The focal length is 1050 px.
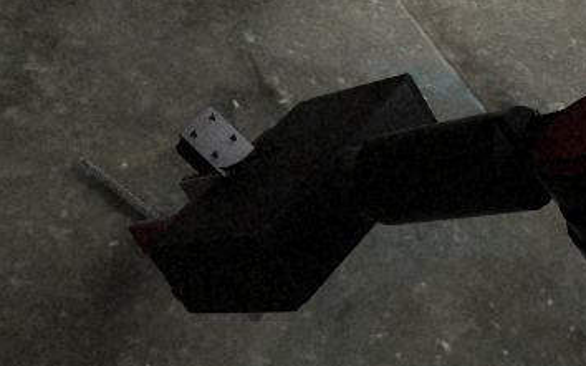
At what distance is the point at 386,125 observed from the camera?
0.53 meters

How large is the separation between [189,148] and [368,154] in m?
0.12

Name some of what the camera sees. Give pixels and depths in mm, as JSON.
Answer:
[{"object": "thin metal rod", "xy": [101, 178], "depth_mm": 655}]

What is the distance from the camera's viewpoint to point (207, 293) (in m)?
0.52

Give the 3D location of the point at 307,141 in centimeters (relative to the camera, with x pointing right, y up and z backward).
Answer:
(0.7, 2.1, -54.0)

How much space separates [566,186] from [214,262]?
0.18 metres

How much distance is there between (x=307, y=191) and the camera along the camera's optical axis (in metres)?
0.49

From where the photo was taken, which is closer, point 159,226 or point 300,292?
point 300,292

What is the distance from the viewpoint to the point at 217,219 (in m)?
0.51

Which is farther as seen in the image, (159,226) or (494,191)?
(159,226)

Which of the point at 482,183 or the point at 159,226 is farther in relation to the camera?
the point at 159,226

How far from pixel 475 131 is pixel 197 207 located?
0.551ft

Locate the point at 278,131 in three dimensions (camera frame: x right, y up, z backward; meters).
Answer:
(-0.008, 0.028, -0.583)

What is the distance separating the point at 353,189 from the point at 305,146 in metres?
0.05

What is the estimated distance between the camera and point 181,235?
1.701 feet

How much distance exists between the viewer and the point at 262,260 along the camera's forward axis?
47.3 centimetres

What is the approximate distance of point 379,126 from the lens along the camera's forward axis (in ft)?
1.74

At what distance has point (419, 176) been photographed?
17.89 inches
